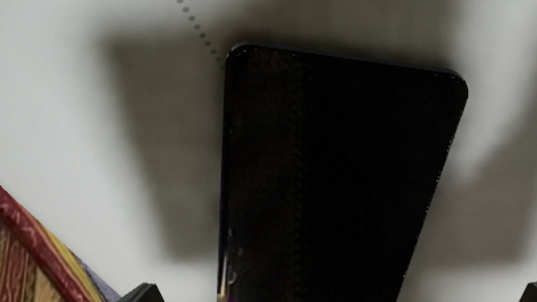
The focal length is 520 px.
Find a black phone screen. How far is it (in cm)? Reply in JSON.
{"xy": [314, 158], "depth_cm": 16.5}
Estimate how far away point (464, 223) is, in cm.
18.8
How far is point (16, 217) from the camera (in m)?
0.42
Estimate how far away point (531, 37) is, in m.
0.15
